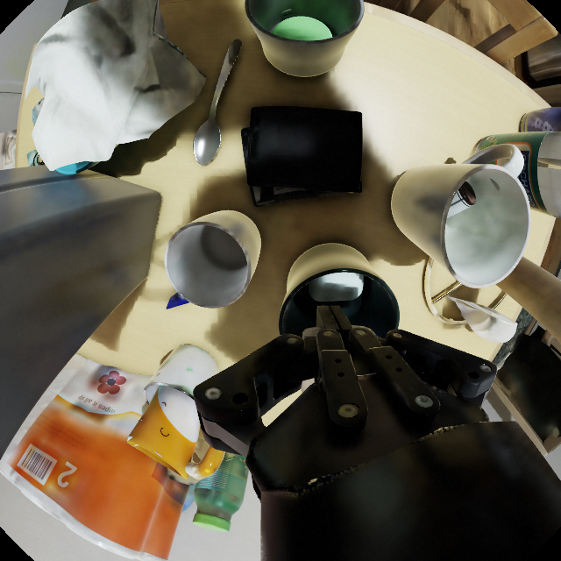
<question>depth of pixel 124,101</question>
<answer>14cm</answer>
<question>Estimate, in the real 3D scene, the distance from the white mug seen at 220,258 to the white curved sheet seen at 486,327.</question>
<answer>34cm</answer>
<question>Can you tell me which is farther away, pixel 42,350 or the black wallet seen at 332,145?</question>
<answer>The black wallet seen at 332,145</answer>
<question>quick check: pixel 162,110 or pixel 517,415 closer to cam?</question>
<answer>Pixel 162,110</answer>
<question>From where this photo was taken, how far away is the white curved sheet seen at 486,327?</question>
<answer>25cm</answer>
